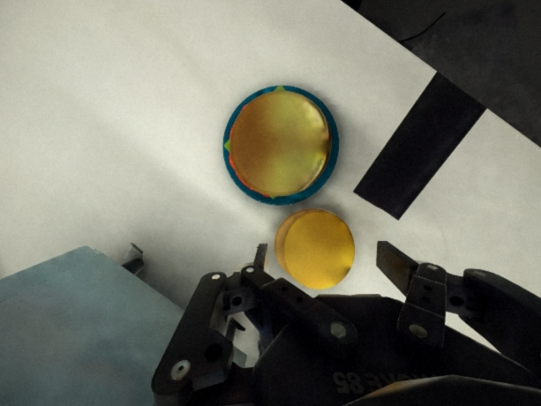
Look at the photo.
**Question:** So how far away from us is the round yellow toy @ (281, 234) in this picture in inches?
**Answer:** 6

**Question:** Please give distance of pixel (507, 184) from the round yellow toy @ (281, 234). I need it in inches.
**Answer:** 8

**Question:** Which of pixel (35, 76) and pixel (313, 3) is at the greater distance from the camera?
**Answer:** pixel (35, 76)

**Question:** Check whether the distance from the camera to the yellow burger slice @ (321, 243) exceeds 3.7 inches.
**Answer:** Yes.

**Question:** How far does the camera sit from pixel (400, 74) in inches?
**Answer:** 6

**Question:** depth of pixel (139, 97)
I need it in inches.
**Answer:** 7

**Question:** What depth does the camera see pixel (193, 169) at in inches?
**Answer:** 7

